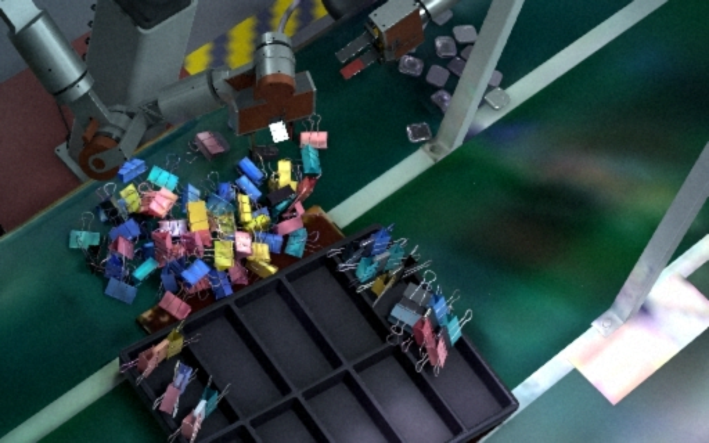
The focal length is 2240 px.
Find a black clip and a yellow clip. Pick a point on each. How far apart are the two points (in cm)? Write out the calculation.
Black clip: at (104, 205), depth ≈ 407.9 cm
Yellow clip: at (197, 218), depth ≈ 406.3 cm
Offset in the image plane ≈ 17.2 cm
Depth offset = 407.9 - 406.3 = 1.6 cm
Straight-line distance = √(offset in the image plane² + depth offset²) = √(17.2² + 1.6²) = 17.3 cm
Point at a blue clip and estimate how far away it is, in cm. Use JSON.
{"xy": [194, 277], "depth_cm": 400.5}
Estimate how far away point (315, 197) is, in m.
4.232
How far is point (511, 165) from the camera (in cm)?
437.6
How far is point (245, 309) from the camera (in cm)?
403.3
